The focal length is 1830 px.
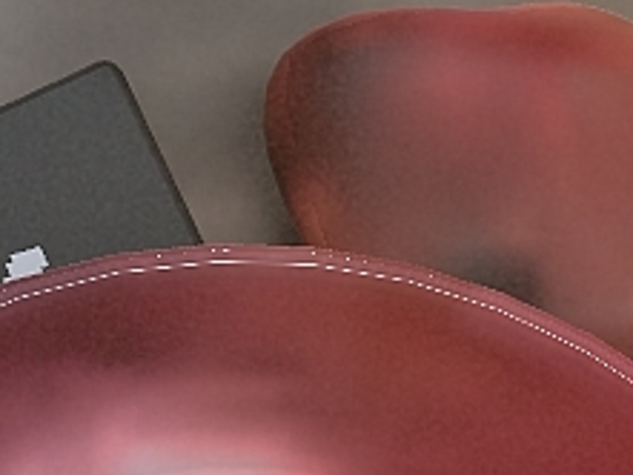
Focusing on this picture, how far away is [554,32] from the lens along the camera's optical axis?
10.78 inches

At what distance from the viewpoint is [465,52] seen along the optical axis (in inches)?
10.58

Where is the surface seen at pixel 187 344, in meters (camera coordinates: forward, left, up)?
(0.226, 0.016, -0.013)

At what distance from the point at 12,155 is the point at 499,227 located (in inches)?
2.88

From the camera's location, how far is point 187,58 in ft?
1.00

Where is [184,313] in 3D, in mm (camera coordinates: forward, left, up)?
(222, 16, -9)

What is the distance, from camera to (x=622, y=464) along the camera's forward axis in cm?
22.4

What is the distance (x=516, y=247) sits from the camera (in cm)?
25.6

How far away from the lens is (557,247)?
257mm

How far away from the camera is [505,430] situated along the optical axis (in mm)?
230

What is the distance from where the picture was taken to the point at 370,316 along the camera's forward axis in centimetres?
22.4

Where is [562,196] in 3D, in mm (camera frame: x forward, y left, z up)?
(259, -35, 6)

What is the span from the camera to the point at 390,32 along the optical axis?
271 millimetres
